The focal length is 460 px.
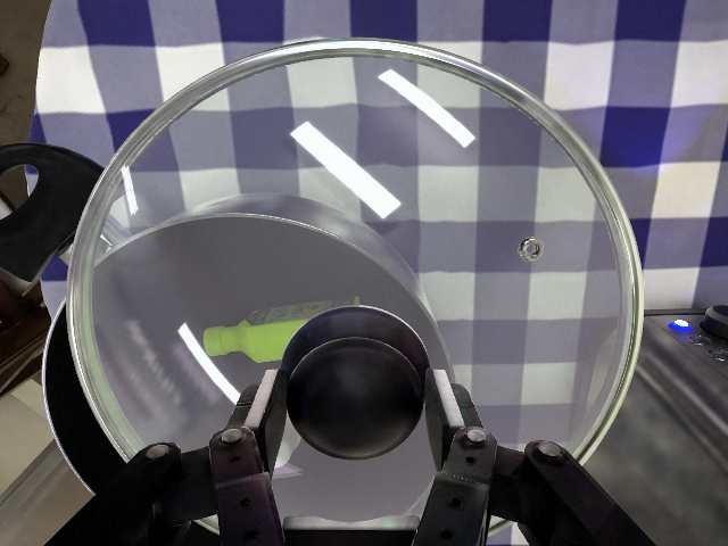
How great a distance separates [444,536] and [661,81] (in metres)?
0.34

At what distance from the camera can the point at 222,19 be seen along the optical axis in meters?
0.30

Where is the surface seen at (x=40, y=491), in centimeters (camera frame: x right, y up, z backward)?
(-73.2, -49.5, -104.5)

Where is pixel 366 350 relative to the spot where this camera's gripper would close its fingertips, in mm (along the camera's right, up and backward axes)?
(4, 17, 22)

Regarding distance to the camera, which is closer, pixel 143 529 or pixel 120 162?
pixel 143 529

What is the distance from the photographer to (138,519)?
10.7 centimetres

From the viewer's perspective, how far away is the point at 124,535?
0.10m

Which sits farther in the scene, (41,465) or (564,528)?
(41,465)

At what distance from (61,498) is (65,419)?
3.388 feet

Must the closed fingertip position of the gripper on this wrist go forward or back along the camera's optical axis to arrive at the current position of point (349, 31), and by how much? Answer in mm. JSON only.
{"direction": "forward", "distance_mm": 125}

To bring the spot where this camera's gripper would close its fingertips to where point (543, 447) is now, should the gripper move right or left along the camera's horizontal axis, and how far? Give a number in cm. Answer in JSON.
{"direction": "right", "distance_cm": 5.1}

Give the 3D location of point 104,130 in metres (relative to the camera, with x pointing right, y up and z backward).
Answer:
(-0.181, 0.099, -0.322)

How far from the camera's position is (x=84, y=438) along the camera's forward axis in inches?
11.84

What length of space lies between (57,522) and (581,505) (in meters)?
1.28

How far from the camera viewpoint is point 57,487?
1.08m

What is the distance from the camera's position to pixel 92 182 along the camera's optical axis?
0.769ft

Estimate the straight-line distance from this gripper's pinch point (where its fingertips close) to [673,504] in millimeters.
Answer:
229

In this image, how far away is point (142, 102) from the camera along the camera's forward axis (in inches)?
12.46

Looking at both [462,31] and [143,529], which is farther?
[462,31]

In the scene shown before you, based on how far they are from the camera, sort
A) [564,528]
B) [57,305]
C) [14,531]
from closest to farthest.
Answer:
[564,528] → [57,305] → [14,531]

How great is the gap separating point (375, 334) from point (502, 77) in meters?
0.10

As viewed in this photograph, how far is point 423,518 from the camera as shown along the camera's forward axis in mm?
97

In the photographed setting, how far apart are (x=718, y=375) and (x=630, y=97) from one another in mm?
189

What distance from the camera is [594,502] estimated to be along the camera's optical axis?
10.7cm

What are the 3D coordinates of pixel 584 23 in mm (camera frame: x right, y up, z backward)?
(144, 163, -302)

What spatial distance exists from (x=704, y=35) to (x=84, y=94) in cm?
41.6

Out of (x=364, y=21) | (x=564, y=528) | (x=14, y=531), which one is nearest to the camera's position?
(x=564, y=528)
